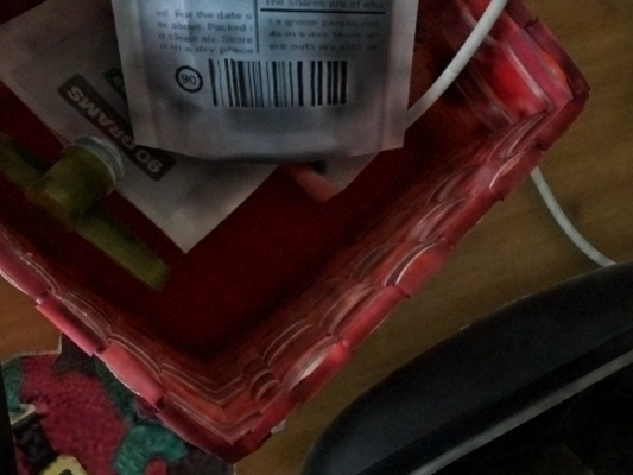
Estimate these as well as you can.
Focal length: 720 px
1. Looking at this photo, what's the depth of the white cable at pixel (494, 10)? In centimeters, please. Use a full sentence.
The white cable at pixel (494, 10) has a depth from the camera of 17.6 centimeters.
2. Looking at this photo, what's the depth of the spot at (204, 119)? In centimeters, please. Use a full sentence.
The spot at (204, 119) has a depth from the camera of 18.7 centimeters.
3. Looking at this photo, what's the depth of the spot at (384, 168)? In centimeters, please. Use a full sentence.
The spot at (384, 168) has a depth from the camera of 25.6 centimeters.
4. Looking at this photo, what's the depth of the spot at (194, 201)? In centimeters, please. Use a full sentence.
The spot at (194, 201) has a depth from the camera of 20.0 centimeters.
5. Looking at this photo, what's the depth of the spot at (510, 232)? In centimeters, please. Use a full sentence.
The spot at (510, 232) has a depth from the camera of 26.6 centimeters.
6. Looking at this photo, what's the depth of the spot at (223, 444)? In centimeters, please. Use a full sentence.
The spot at (223, 444) has a depth from the camera of 15.7 centimeters.
